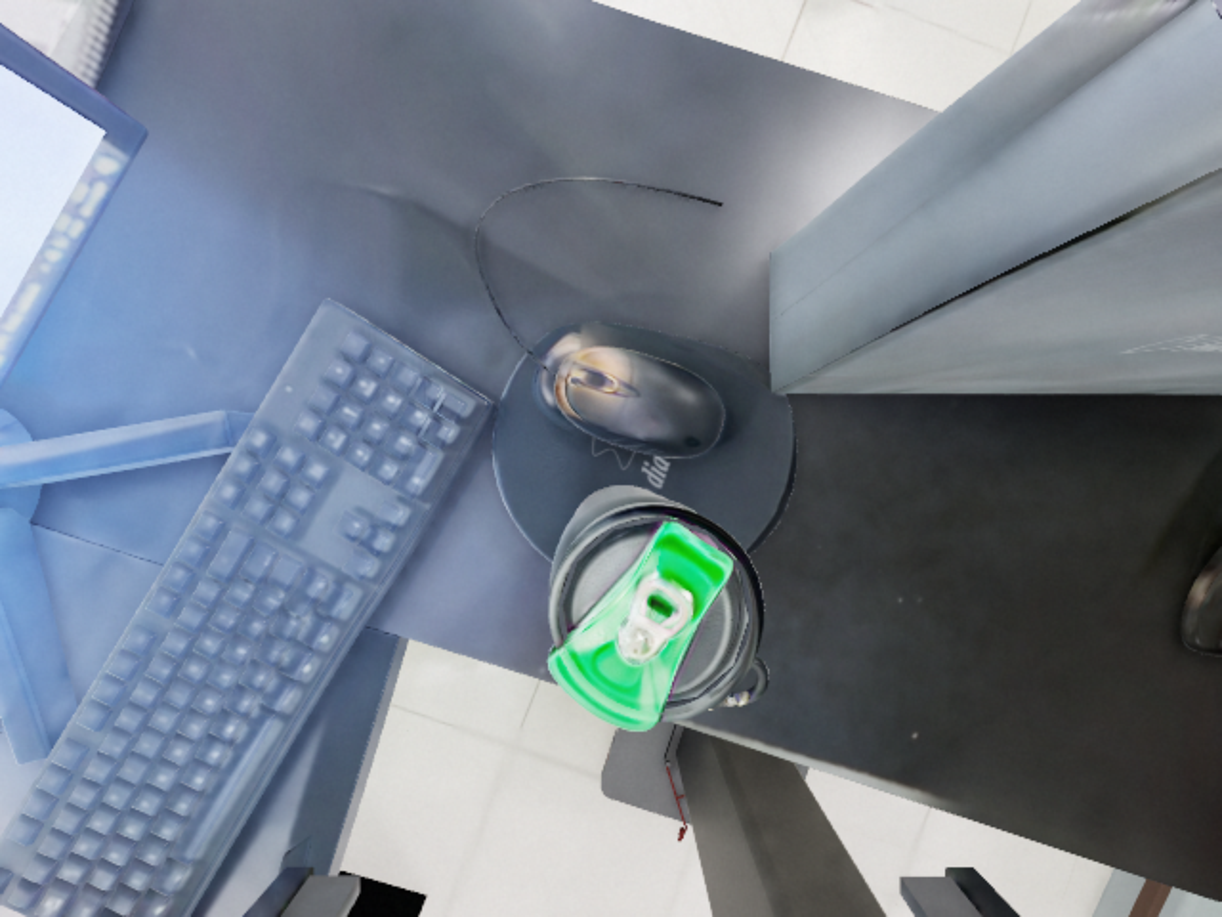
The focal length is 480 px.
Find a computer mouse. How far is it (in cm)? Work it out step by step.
Pixel: (646, 413)
Opposite edges: (556, 377), (721, 427)
Apparent span = √((721 − 556)² + (427 − 377)²) = 172 px
Actual span ≈ 11.1 cm
Depth = focal length × actual span / apparent span = 480 × 11.1 / 172 = 31.0 cm
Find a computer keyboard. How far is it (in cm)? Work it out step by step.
Pixel: (199, 703)
Opposite edges: (149, 591), (321, 695)
Apparent span = √((321 − 149)² + (695 − 591)²) = 201 px
Actual span ≈ 12.3 cm
Depth = focal length × actual span / apparent span = 480 × 12.3 / 201 = 29.4 cm
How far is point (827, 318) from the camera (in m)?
0.26
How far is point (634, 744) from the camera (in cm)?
103.7
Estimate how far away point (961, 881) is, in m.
0.07
